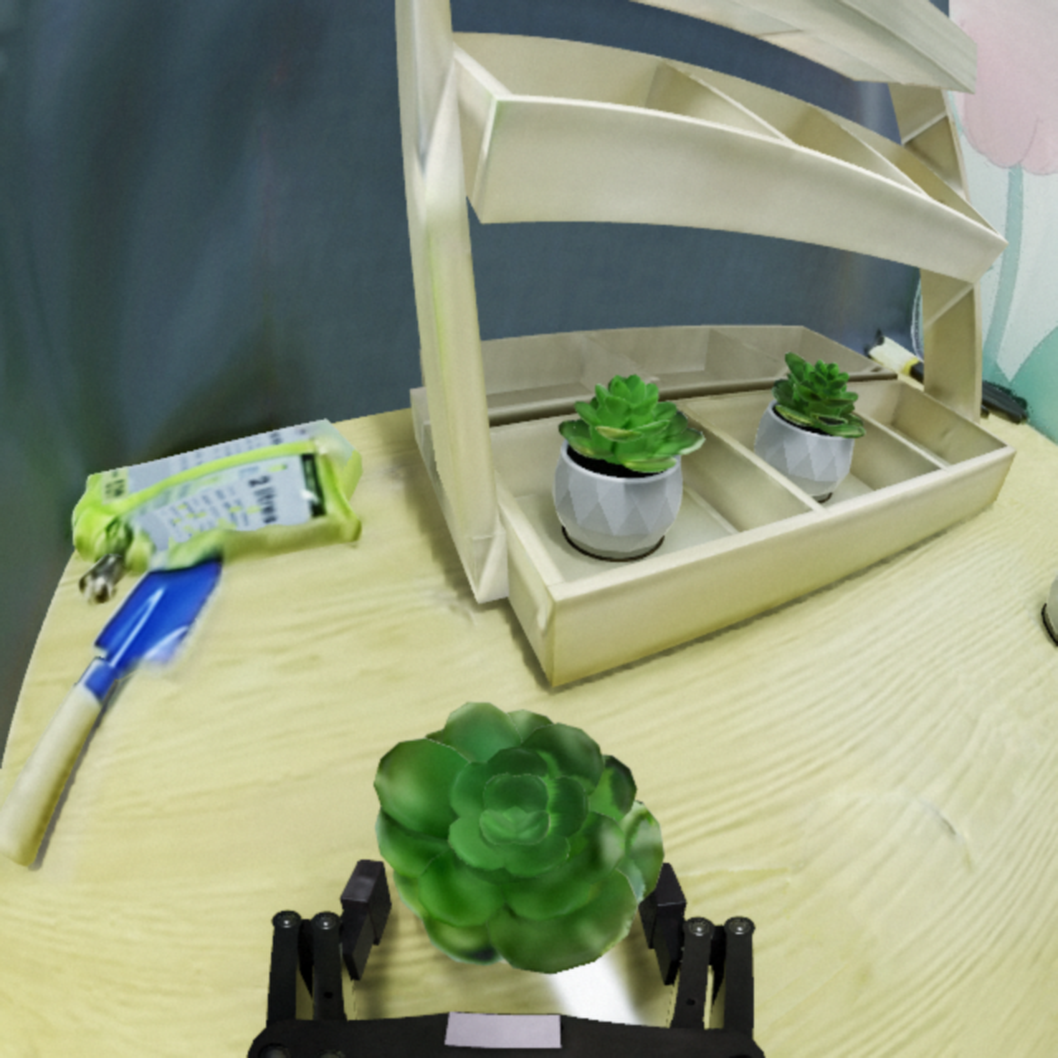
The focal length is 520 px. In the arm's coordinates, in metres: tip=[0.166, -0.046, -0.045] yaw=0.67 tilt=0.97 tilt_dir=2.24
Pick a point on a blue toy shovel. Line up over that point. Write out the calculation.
Blue toy shovel: at (133, 638)
Spot straight below the gripper: (515, 909)
Gap right in the image ~ -0.193 m
Gap up in the image ~ 0.096 m
Image right, in the arm's axes = (cos(yaw), sin(yaw)) = (cos(0.67), sin(0.67)) = (0.784, 0.621)
Image up, in the arm's axes = (-sin(yaw), cos(yaw)) = (-0.621, 0.784)
Move = gap right * image right + gap up * image up = -0.193 * (0.784, 0.621) + 0.096 * (-0.621, 0.784) = (-0.211, -0.045) m
New position = tip + move = (0.166, -0.046) + (-0.211, -0.045) = (-0.045, -0.091) m
Distance to move = sqrt((-0.211)**2 + (-0.045)**2) = 0.216 m
Lined up already (within 0.02 m)? 0.216 >= 0.02, so no
